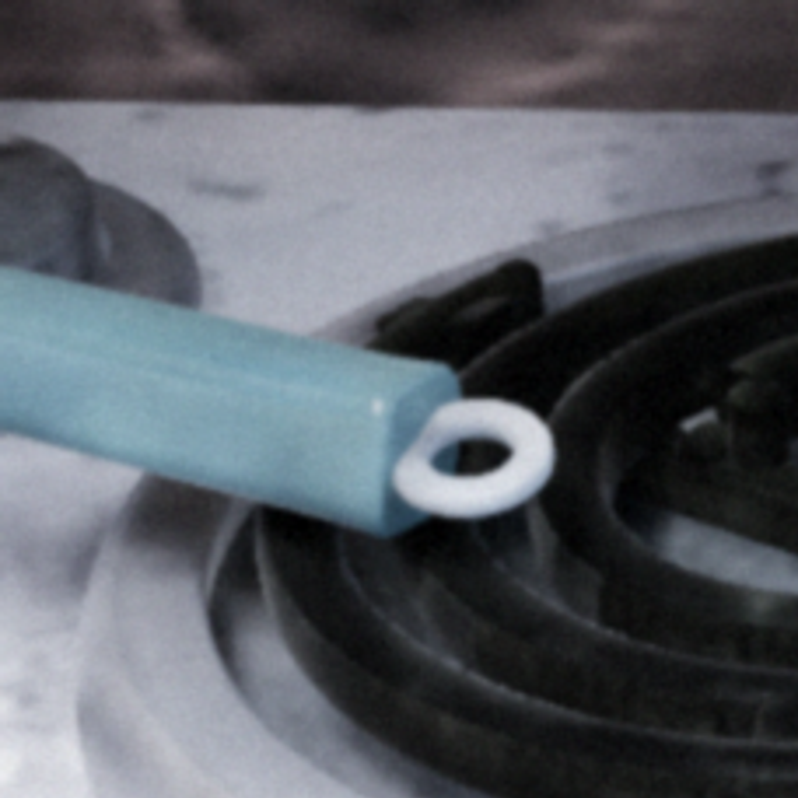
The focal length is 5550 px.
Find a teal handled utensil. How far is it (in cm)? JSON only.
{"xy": [138, 362], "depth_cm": 45.1}
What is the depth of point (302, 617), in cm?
44.5
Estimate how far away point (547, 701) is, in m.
0.44
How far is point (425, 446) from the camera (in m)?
0.45
